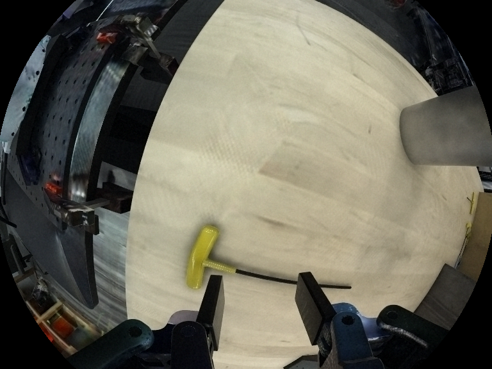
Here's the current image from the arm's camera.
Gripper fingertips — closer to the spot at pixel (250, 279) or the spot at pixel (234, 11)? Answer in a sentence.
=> Considering the spot at pixel (250, 279) and the spot at pixel (234, 11), the one nearest the gripper tips turns out to be the spot at pixel (250, 279).
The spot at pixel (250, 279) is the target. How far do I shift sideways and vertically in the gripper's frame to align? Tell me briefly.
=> Move 0.4 cm left and 5.7 cm down.
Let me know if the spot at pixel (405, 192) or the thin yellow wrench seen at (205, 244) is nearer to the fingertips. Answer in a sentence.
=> Between the spot at pixel (405, 192) and the thin yellow wrench seen at (205, 244), the end effector is closest to the thin yellow wrench seen at (205, 244).
